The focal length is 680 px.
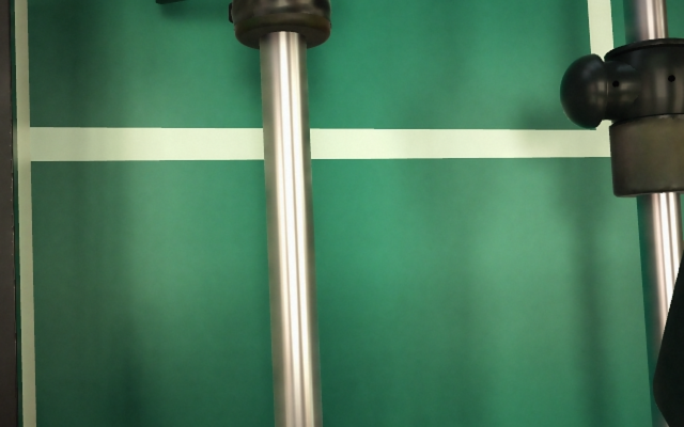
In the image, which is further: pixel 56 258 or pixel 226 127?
pixel 226 127

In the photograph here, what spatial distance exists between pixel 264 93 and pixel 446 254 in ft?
0.45

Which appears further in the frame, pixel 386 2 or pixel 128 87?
pixel 386 2

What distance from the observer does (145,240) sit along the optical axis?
0.29m

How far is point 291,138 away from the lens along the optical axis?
22.3cm

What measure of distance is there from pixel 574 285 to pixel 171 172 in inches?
8.02

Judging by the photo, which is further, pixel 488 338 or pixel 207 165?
pixel 488 338

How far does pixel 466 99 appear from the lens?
13.15 inches

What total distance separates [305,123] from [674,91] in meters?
0.14

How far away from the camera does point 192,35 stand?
30.0cm

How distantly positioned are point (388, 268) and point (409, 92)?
8.4 cm

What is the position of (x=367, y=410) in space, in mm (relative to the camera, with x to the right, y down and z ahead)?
(11, 89, 310)

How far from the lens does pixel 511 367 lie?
1.087 feet

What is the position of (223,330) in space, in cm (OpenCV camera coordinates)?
(-5.1, 5.0, 29.5)

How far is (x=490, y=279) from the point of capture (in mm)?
331

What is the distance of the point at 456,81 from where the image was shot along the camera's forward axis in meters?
0.33

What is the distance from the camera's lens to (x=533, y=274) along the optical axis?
13.30 inches
